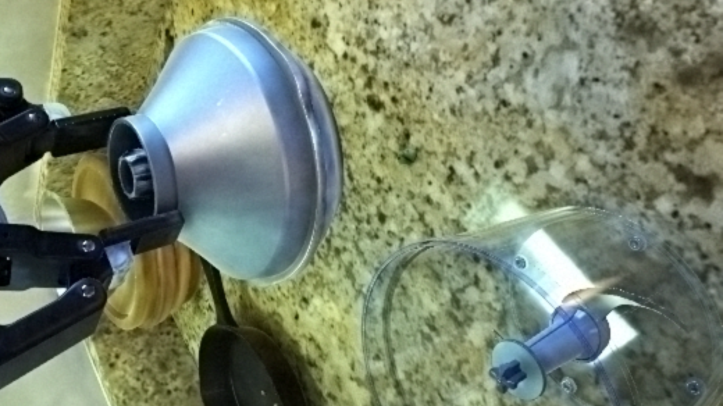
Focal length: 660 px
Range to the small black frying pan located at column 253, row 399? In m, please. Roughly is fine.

0.65

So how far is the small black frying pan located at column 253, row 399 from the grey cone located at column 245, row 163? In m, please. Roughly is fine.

0.45

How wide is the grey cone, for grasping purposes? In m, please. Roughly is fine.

0.10

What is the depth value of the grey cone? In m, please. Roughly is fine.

0.28

